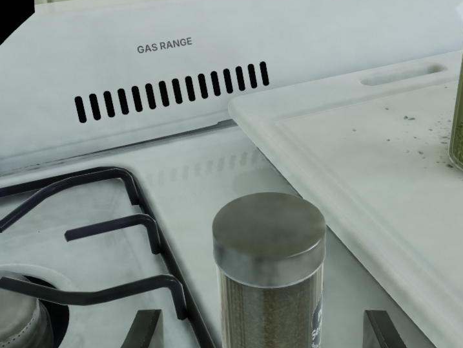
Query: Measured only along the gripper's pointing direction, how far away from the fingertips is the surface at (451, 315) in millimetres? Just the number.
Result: 66
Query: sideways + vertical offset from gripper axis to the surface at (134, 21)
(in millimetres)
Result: left: 92, up: 108
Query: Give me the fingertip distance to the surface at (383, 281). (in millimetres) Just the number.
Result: 113
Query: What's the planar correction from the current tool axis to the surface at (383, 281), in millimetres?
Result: right: 60, down: 21
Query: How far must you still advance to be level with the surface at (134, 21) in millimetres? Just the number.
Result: 298
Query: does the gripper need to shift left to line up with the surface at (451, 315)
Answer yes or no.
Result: No.
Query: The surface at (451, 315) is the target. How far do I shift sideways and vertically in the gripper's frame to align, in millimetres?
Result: right: 83, down: 26
